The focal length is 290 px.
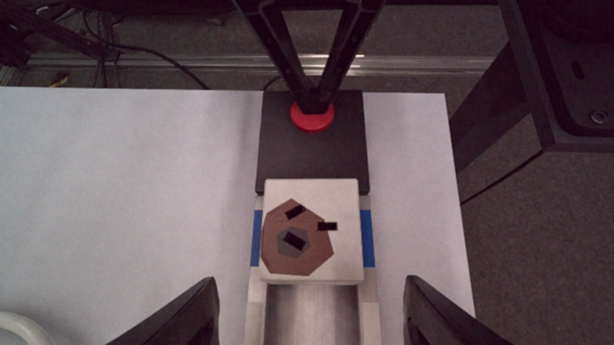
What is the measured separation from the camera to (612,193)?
2.598 feet

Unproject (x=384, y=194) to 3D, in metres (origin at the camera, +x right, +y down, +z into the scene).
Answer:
(0.051, 0.014, 0.187)

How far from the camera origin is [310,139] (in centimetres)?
16.9

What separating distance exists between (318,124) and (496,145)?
0.896m

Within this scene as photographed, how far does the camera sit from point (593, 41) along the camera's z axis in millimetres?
198

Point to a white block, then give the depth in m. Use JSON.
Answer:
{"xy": [320, 249], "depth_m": 0.123}

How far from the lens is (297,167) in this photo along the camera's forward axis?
16.2 centimetres

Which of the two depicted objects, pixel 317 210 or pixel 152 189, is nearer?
pixel 317 210

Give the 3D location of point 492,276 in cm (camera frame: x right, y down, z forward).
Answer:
(46.5, 26.2, 72.1)

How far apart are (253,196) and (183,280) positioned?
0.213ft

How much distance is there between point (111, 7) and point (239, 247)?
4.443 feet

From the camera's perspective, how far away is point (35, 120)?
22.0 cm

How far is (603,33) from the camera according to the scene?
0.628 feet

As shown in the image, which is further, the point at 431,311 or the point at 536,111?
the point at 536,111

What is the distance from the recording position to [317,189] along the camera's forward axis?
0.133 meters

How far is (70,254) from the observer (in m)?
0.180

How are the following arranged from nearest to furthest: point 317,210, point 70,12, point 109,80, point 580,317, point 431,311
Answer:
1. point 431,311
2. point 317,210
3. point 580,317
4. point 109,80
5. point 70,12

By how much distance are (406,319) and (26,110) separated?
0.299m
